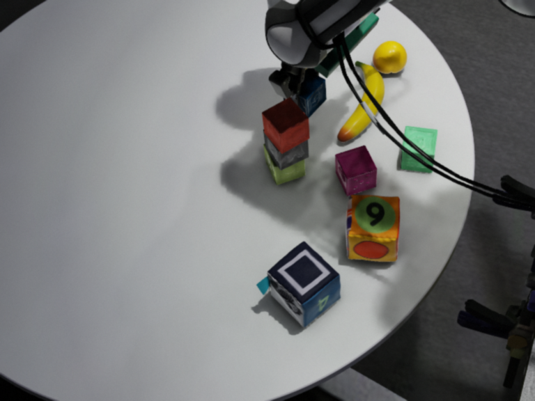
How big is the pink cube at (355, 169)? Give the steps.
True span ≈ 7.4 cm
Edges: (349, 149), (363, 191)
Span in the image = √((363 - 349)² + (191 - 149)²) = 44 px
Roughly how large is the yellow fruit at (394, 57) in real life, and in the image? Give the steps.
True span ≈ 6.2 cm
Edges: (372, 57), (407, 57)
Span in the image = 407 - 372 = 35 px
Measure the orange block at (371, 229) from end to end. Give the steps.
True span ≈ 10.3 cm
Edges: (370, 260), (374, 195)
Span in the image = √((374 - 370)² + (260 - 195)²) = 65 px
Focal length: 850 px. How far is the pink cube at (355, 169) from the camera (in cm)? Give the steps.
Depth = focal length × true span / span in the image = 850 × 7.4 / 44 = 143.0 cm
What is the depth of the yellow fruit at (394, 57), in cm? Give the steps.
Depth = focal length × true span / span in the image = 850 × 6.2 / 35 = 150.6 cm
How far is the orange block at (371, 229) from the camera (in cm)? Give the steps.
Depth = focal length × true span / span in the image = 850 × 10.3 / 65 = 134.7 cm
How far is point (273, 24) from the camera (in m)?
1.139
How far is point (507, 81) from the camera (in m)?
2.464
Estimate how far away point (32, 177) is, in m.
1.496
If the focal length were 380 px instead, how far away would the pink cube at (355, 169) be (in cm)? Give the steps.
Depth = focal length × true span / span in the image = 380 × 7.4 / 44 = 63.9 cm
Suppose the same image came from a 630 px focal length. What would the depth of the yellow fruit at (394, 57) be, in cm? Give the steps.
Depth = focal length × true span / span in the image = 630 × 6.2 / 35 = 111.6 cm
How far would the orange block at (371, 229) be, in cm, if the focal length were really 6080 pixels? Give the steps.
Depth = focal length × true span / span in the image = 6080 × 10.3 / 65 = 963.4 cm
